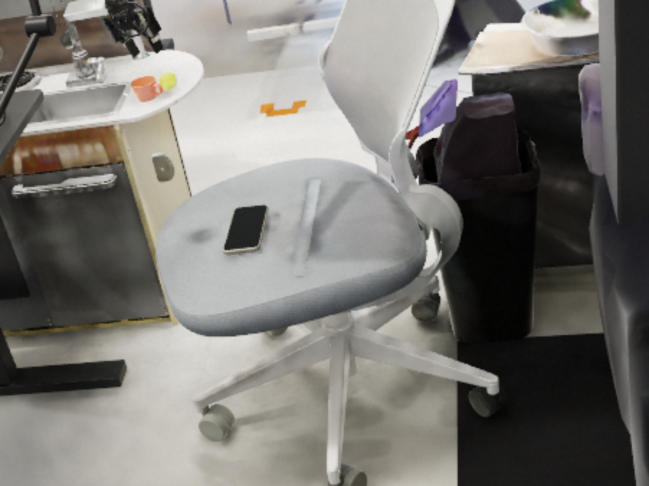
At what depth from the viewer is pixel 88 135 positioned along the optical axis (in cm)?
227.1

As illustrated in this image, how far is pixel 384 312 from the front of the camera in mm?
2213

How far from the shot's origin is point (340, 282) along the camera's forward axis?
5.839 feet

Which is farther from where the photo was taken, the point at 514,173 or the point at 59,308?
the point at 59,308

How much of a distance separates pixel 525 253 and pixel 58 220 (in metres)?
1.06

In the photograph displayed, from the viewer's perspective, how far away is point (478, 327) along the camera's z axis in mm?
2270

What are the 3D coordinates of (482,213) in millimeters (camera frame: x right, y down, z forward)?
(321, -60, 2116)

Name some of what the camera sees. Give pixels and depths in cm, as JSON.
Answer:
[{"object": "sink", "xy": [56, 104], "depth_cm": 244.8}, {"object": "black bin", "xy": [481, 144], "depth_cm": 207.6}, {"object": "chair", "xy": [379, 249], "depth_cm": 184.4}, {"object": "ruler", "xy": [304, 242], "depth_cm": 189.5}, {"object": "phone", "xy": [251, 233], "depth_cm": 193.5}, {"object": "cabinet door", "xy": [75, 279], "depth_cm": 248.6}]

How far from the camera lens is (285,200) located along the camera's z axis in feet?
6.69

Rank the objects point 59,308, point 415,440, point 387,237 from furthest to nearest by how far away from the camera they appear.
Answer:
point 59,308
point 415,440
point 387,237

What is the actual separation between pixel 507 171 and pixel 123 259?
0.93 metres

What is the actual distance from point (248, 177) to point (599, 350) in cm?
82.5

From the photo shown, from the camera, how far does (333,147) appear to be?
126.38 inches

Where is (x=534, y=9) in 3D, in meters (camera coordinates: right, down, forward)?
(0.457, -0.509, 2.266)

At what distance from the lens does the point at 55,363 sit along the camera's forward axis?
248.6cm

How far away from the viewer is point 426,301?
2355mm

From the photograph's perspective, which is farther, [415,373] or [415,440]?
[415,373]

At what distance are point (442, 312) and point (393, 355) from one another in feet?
1.15
